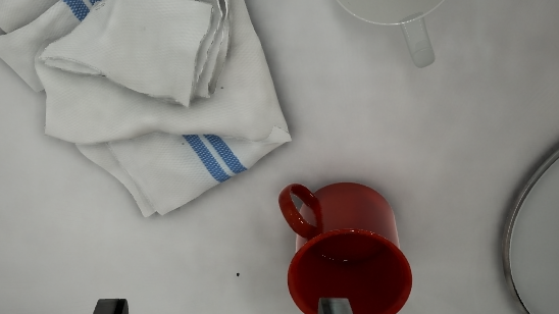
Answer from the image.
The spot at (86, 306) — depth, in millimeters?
Depth: 655 mm.
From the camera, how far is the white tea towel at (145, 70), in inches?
Close to 20 in.
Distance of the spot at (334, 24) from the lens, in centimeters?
Close to 52 cm.
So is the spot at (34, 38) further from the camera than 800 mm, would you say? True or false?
False
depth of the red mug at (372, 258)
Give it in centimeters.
Close to 60 cm.
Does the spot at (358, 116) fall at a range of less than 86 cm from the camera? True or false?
True
